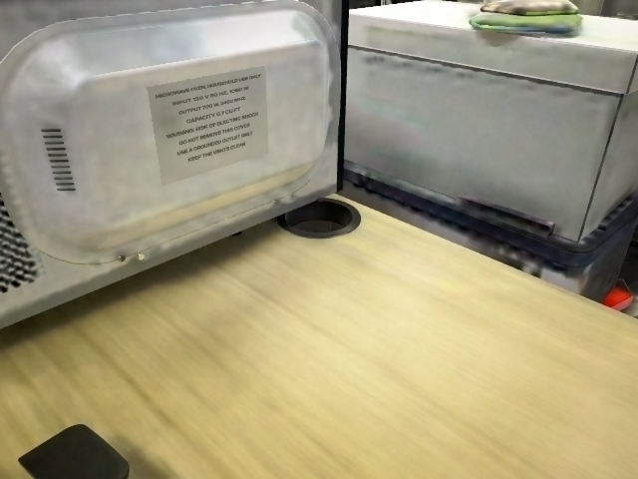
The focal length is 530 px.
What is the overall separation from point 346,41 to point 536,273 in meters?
0.40

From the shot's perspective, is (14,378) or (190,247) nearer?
(14,378)

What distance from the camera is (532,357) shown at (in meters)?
0.41

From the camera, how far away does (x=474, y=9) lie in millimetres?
816

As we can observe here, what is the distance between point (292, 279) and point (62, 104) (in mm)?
242

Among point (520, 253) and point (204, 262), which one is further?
point (520, 253)

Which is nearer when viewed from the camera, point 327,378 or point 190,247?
point 327,378

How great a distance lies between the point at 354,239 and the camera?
1.831ft

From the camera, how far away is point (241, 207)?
51.6 cm

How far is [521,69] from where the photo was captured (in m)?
0.63

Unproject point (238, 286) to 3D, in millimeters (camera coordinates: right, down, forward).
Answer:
(-73, 43, 484)

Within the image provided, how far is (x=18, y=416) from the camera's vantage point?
355 mm

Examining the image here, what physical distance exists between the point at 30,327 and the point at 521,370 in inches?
15.34

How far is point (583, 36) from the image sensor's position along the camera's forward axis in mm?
617

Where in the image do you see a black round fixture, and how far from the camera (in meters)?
(291,219), 0.624 meters

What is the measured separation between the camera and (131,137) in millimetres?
377

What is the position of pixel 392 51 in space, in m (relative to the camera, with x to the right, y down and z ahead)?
(0.103, -0.265, 0.748)

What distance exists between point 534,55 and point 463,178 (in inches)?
7.52
